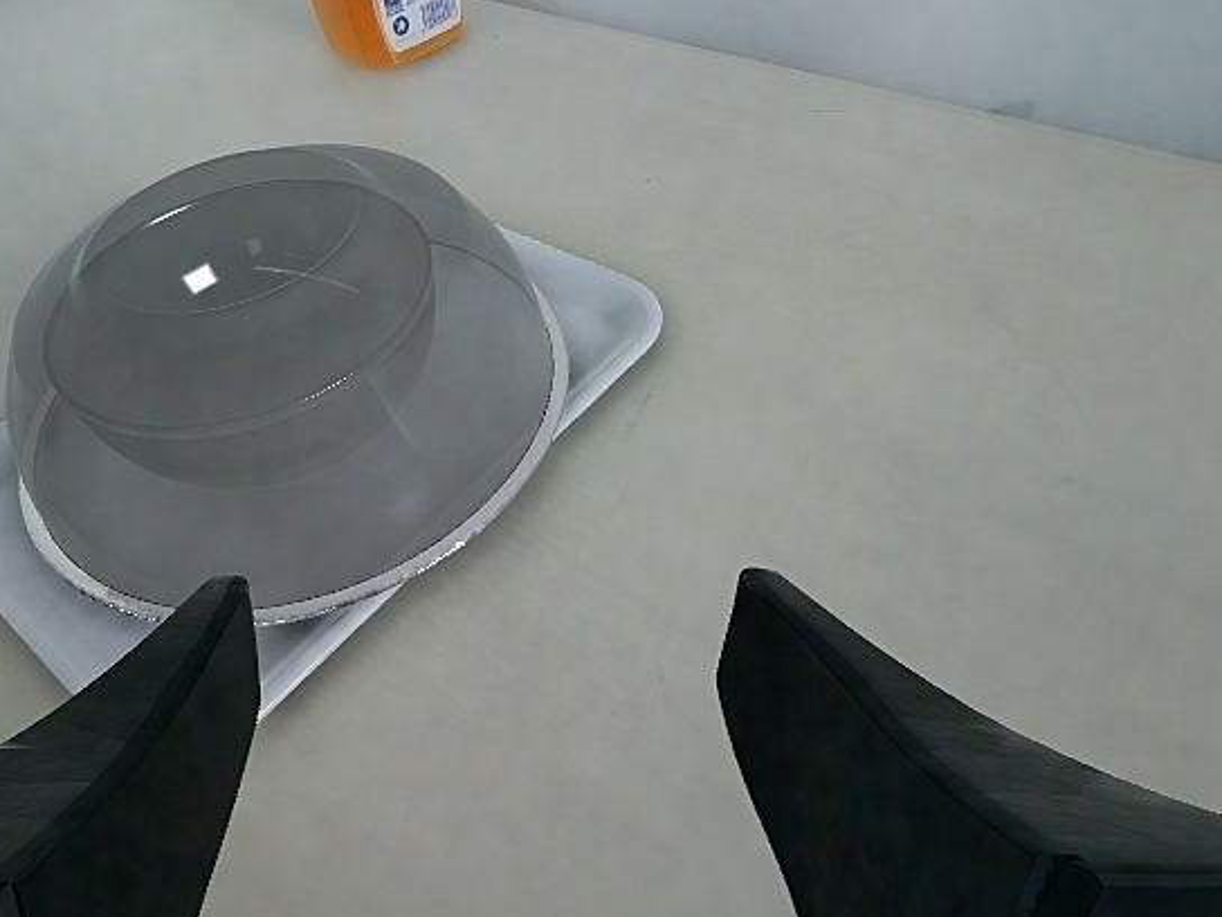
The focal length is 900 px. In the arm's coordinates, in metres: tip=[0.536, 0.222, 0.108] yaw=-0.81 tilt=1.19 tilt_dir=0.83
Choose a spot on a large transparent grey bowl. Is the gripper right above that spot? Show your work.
Large transparent grey bowl: at (308, 443)
Spot straight below the gripper: (569, 910)
Offset right in the picture ≈ -0.063 m
Offset up in the picture ≈ 0.114 m
Picture right, in the arm's axes = (cos(yaw), sin(yaw)) = (cos(-0.81), sin(-0.81)) = (0.689, -0.724)
Picture up, in the arm's axes = (-sin(yaw), cos(yaw)) = (0.724, 0.689)
Move = offset right × picture right + offset up × picture up = -0.063 × (0.689, -0.724) + 0.114 × (0.724, 0.689) = (0.039, 0.124) m
New position = tip + move = (0.536, 0.222) + (0.039, 0.124) = (0.575, 0.346) m
Length of the move = √(0.039² + 0.124²) = 0.130 m
Lined up (within 0.02 m)? 0.130 ≥ 0.02, so no
